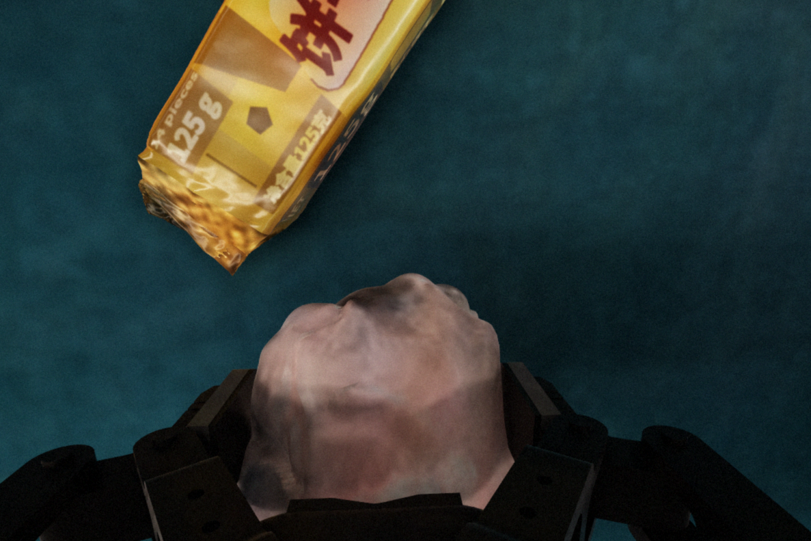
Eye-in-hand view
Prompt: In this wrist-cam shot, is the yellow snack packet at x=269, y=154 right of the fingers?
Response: no

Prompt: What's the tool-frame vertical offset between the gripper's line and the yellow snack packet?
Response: up: 3 in

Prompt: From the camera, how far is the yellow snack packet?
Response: 7 in

